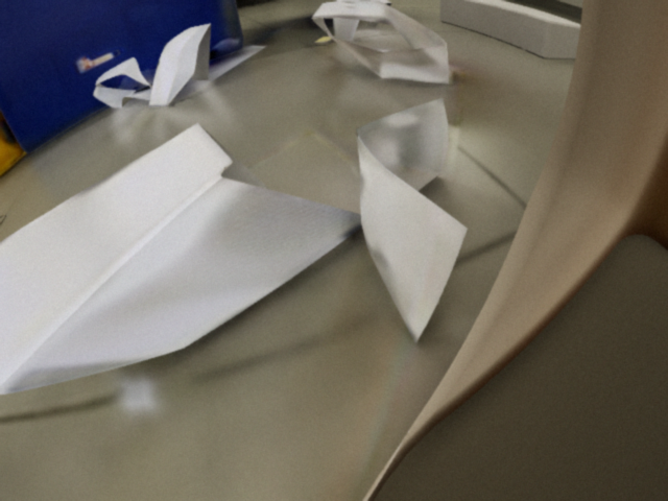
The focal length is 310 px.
Prompt: What's the z-distance of the folded white paper @ column 85, row 277 from the camera?
1: 12.0 centimeters
2: 3.2 centimeters
3: 6.2 centimeters
4: 1.7 centimeters
Response: 3

Prompt: What's the z-distance of the white paper strip @ column 431, row 52 from the camera?
1: 9.9 centimeters
2: 19.5 centimeters
Response: 2

Prompt: What's the z-distance of the white paper band @ column 412, row 260 from the camera?
1: 7.9 centimeters
2: 5.4 centimeters
Response: 1

Prompt: What's the z-distance of pixel column 653, row 225 from the camera?
1: 20.5 centimeters
2: 10.1 centimeters
Response: 2

Prompt: What's the z-distance of pixel column 531, row 355 from the camera?
1: 11.8 centimeters
2: 8.3 centimeters
Response: 2

Prompt: What's the z-distance of pixel column 125, row 404 from the camera?
1: 8.5 centimeters
2: 14.5 centimeters
Response: 1

